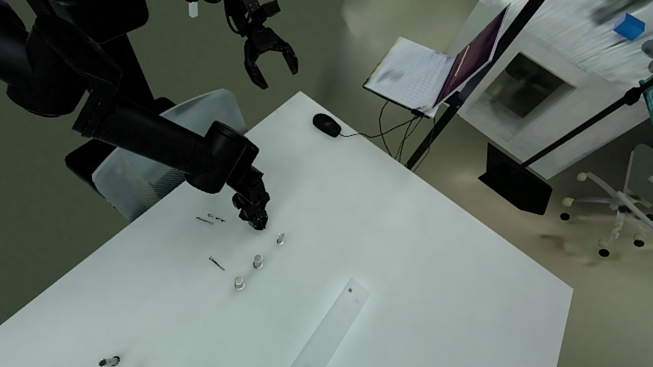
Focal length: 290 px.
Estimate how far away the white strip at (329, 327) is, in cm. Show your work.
Physical span ≈ 7.0 cm
Endpoints: (321, 322), (343, 337)
Span in the image = sqrt((343 - 321)^2 + (337 - 322)^2) = 27 px
Depth = focal length * physical span / span in the image = 290 * 7.0 / 27 = 75.2 cm
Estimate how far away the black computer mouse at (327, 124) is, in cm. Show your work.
Physical span ≈ 11.1 cm
Endpoints: (313, 117), (340, 131)
Span in the image = sqrt((340 - 313)^2 + (131 - 117)^2) = 30 px
Depth = focal length * physical span / span in the image = 290 * 11.1 / 30 = 107.3 cm
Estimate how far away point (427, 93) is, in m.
1.04
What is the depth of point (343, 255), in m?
0.89
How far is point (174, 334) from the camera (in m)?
0.71
